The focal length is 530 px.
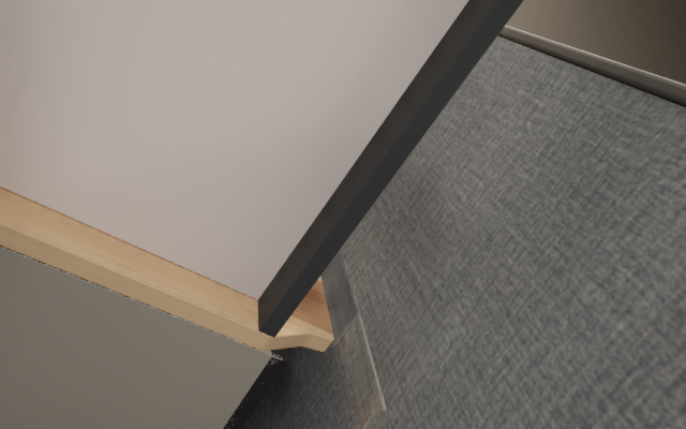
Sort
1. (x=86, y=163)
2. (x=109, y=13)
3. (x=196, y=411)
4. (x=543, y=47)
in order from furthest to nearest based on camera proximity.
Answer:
(x=543, y=47) > (x=196, y=411) > (x=86, y=163) > (x=109, y=13)

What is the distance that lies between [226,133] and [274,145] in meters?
0.026

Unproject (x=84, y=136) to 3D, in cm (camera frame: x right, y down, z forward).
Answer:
(-13.2, -4.0, 26.9)

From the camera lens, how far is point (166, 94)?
10.49 inches

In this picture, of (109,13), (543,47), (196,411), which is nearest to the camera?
(109,13)

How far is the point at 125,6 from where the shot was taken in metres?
0.246

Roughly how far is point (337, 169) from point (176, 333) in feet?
0.422

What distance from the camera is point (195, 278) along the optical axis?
311 millimetres

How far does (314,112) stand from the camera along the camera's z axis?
0.927 ft

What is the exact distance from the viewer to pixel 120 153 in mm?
276

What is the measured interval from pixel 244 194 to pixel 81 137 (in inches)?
3.44

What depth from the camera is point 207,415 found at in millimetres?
329

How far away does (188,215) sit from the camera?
0.298 meters

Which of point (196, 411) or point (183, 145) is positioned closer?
point (183, 145)

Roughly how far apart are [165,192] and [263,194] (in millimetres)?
53

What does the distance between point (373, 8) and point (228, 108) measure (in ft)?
0.293

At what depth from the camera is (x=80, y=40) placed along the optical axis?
249 mm

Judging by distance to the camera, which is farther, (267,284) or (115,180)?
(267,284)

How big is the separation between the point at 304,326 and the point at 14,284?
0.163 meters

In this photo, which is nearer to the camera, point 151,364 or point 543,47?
point 151,364

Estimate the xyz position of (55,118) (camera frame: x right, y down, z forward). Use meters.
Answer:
(-0.143, -0.048, 0.263)

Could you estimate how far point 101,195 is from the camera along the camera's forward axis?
28.5cm

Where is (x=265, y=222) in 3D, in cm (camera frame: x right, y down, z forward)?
(-4.5, 0.5, 30.8)
